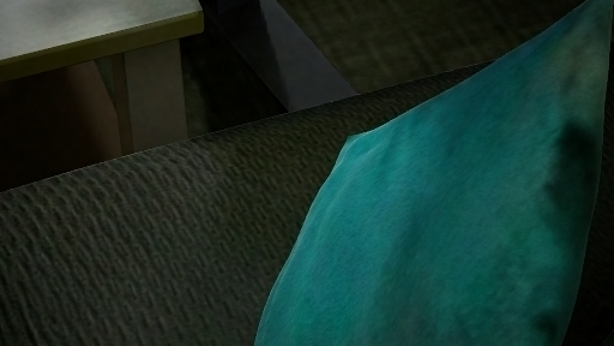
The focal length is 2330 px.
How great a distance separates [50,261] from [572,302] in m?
0.468

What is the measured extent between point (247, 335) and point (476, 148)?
0.889ft

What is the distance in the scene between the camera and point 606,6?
1407 mm

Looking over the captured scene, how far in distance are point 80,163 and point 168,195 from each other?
0.390 metres

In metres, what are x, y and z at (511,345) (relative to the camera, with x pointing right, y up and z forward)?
(0.114, -0.096, 1.301)

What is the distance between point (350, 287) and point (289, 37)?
947 millimetres

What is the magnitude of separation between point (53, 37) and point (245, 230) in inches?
9.89

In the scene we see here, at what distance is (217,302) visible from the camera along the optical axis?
1.621m

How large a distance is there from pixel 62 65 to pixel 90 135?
296mm

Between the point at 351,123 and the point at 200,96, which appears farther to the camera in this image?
the point at 200,96

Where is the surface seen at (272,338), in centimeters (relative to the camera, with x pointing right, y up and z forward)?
(-2.2, -10.6, 149.7)

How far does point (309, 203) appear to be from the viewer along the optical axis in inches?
66.33

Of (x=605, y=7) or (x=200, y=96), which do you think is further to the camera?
(x=200, y=96)

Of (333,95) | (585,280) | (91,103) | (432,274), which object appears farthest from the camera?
(333,95)

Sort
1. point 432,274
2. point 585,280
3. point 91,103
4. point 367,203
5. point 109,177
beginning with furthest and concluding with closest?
point 91,103, point 109,177, point 585,280, point 367,203, point 432,274

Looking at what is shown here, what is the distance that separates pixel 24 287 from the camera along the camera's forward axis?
1.652 m

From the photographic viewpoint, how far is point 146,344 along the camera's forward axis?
160.0 centimetres

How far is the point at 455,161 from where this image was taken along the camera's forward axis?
1.414 m

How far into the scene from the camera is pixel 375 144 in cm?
154.0

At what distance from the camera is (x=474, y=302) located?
1332 mm

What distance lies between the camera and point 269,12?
7.838 ft

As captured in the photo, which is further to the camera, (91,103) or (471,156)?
(91,103)

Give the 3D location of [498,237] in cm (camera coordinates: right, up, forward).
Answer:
(11.1, -3.7, 134.8)
